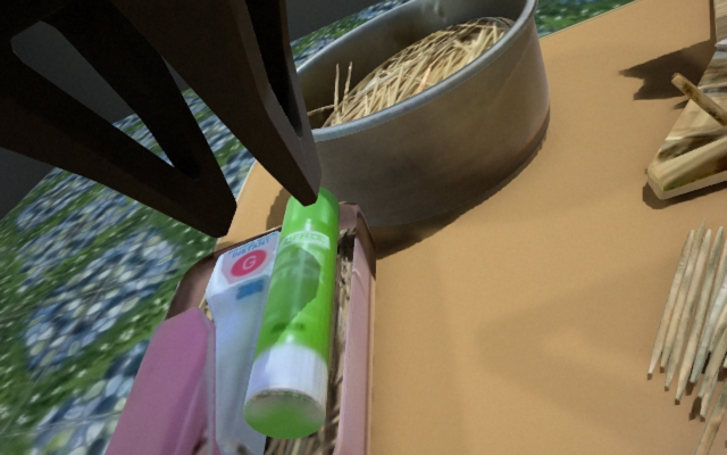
How much depth separates the spot at [277, 314] from the spot at [492, 112] (mm)?
Answer:
40 mm
depth check: the pink tray at [365, 254] vs the green glue stick at [299, 269], which is farther
Answer:
the pink tray
Which one is more in the foreground, the spot at [282, 284] or the spot at [402, 146]?
Answer:
the spot at [282, 284]
From the green glue stick at [299, 269], how far is the spot at [284, 267] (mm)?
Answer:
5 mm
Is the distance from the camera to the spot at [284, 267] smaller than the distance from the camera to the spot at [247, 264]?
Answer:
yes
Distance from camera to the spot at [250, 296]: does it exceed 100 mm?
Answer:
yes
How far is the pink tray at [365, 254] located from the spot at [402, 146] (mm)?
Answer:
38 mm
